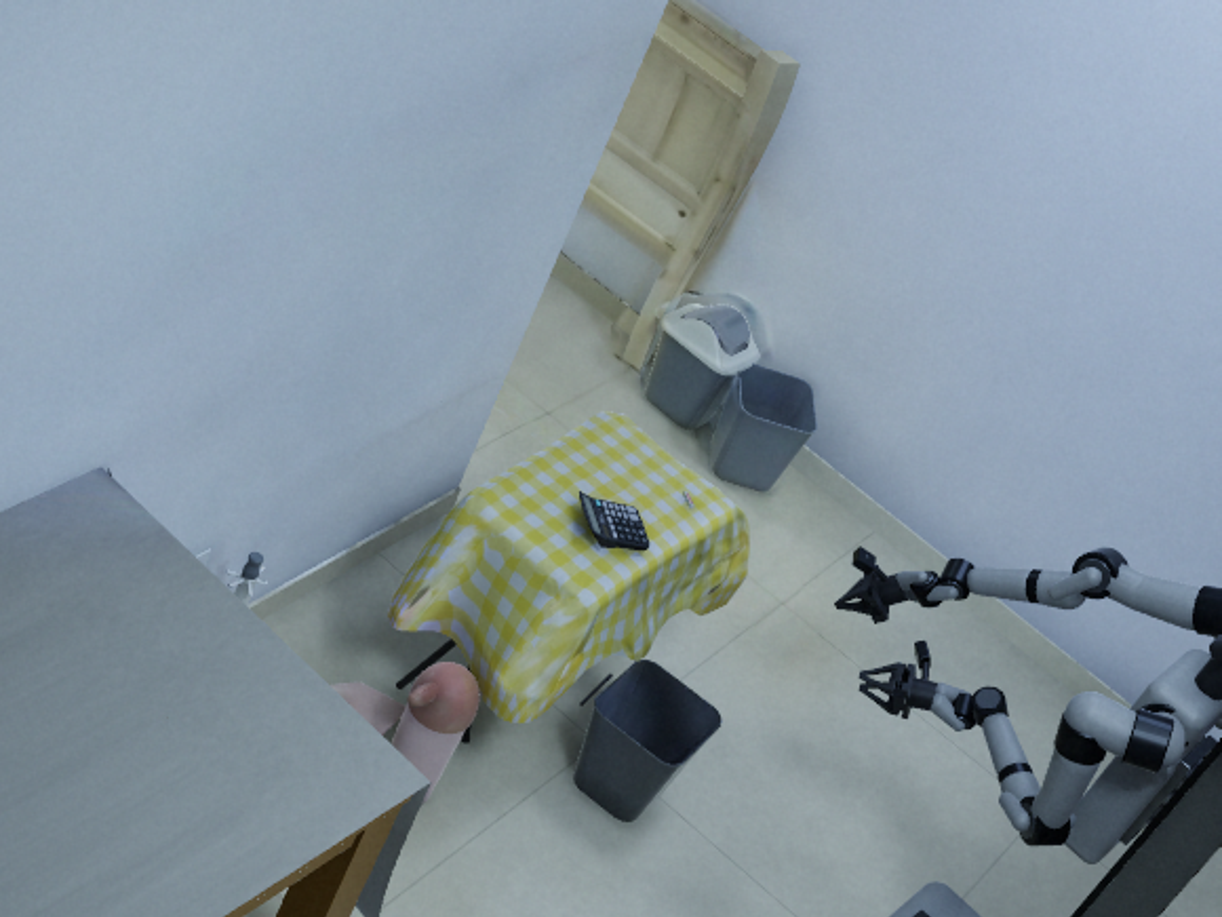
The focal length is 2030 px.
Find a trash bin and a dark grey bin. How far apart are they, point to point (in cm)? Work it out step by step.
Trash bin: at (687, 336), depth ≈ 530.4 cm
Dark grey bin: at (624, 722), depth ≈ 445.0 cm
Offset across the image ≈ 93.8 cm
Depth offset = 530.4 - 445.0 = 85.4 cm
Straight-line distance = √(offset across the image² + depth offset²) = √(93.8² + 85.4²) = 126.9 cm
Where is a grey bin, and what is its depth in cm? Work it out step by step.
Pixel: (755, 426)
Edge pixels: (743, 486), (787, 373)
Size in the image = √((787 - 743)² + (486 - 373)²) = 121 px
Real size ≈ 32.4 cm
Depth = focal length · real size / size in the image = 2030 · 32.4 / 121 = 543.6 cm
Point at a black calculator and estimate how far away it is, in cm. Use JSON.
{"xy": [624, 534], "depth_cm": 403.3}
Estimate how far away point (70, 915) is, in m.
2.786
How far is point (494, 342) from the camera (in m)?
4.446
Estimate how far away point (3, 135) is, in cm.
268.9
